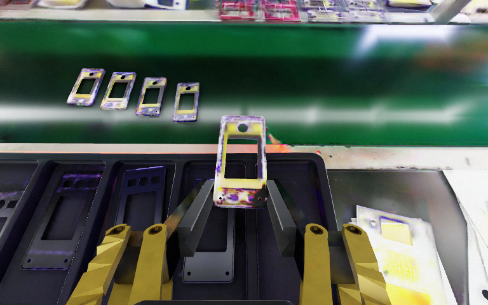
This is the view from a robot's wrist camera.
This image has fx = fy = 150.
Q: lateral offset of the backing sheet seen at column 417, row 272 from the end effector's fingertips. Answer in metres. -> 0.259 meters to the right
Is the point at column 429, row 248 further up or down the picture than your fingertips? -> down
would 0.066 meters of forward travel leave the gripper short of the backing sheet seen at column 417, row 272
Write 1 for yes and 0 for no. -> 0
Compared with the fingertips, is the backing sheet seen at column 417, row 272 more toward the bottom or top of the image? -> bottom
